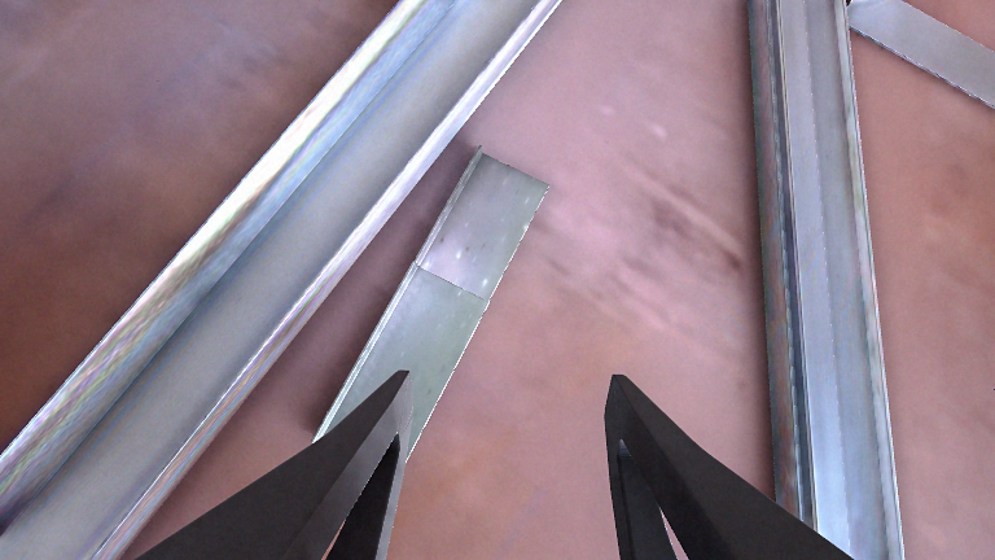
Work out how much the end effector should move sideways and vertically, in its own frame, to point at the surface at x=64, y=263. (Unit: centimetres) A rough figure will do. The in-plane displacement from the gripper axis to the surface at x=64, y=263 amounts to 18 cm to the left and 1 cm down.
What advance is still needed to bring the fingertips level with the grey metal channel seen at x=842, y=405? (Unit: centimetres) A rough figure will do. Along the gripper's pointing direction, the grey metal channel seen at x=842, y=405 lies ahead of the fingertips by 5 cm.
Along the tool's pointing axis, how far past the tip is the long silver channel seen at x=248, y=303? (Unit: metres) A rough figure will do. Measured along the approach axis, the fingertips are short of the long silver channel seen at x=248, y=303 by 0.07 m.
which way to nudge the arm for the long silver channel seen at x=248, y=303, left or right The long silver channel seen at x=248, y=303 is positioned to the gripper's left.
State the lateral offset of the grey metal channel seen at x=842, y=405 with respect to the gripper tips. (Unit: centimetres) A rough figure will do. With respect to the gripper tips, the lateral displacement of the grey metal channel seen at x=842, y=405 is 13 cm to the right.
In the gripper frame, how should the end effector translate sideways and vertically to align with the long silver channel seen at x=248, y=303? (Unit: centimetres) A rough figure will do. To line the gripper up with the long silver channel seen at x=248, y=303 in its own frame, it should move 10 cm to the left and 2 cm down.
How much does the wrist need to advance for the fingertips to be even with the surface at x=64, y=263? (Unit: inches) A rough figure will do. Along the tool axis, the surface at x=64, y=263 sits beyond the tool tip by 3 in.
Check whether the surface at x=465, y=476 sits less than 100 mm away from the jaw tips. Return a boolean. True
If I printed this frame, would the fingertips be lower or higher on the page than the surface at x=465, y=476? In the frame, the fingertips appear higher than the surface at x=465, y=476.
